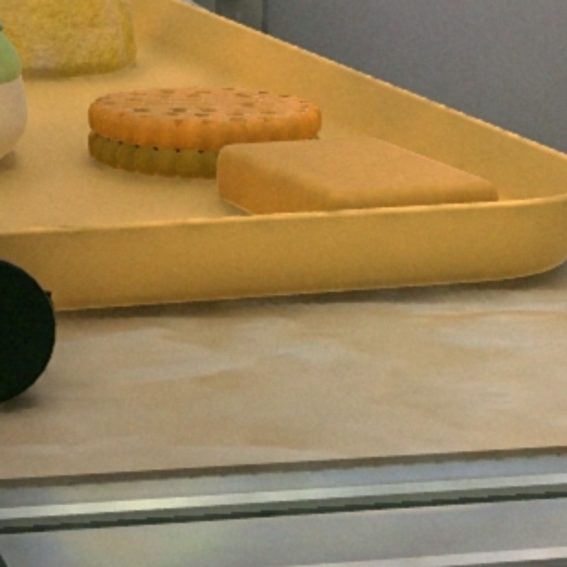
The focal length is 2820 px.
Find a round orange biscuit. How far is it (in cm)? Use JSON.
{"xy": [186, 129], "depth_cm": 56.4}
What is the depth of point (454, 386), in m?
0.433
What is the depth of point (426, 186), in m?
0.514
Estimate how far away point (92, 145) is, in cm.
58.1
